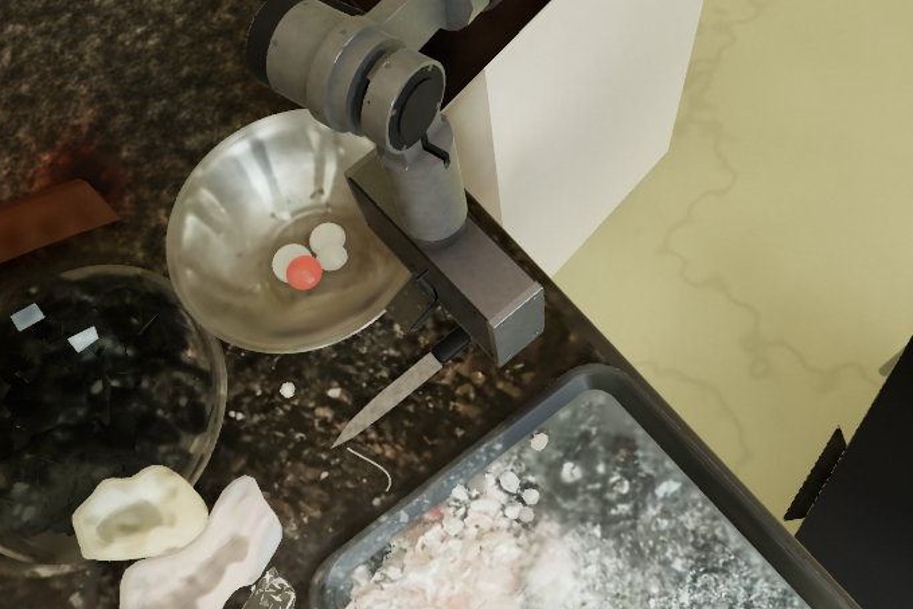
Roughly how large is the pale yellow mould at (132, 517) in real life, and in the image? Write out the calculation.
True size ≈ 10.3 cm
Edges: (76, 534), (200, 497)
Apparent size = √((200 − 76)² + (534 − 497)²) = 129 px
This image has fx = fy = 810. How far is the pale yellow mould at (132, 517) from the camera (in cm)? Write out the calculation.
Distance = focal length × true size / apparent size = 810 × 10.3 / 129 = 64.7 cm
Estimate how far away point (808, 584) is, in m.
0.599
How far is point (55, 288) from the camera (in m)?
0.809
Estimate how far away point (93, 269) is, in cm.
80.3
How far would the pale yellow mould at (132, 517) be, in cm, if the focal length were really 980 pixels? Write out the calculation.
Distance = focal length × true size / apparent size = 980 × 10.3 / 129 = 78.2 cm
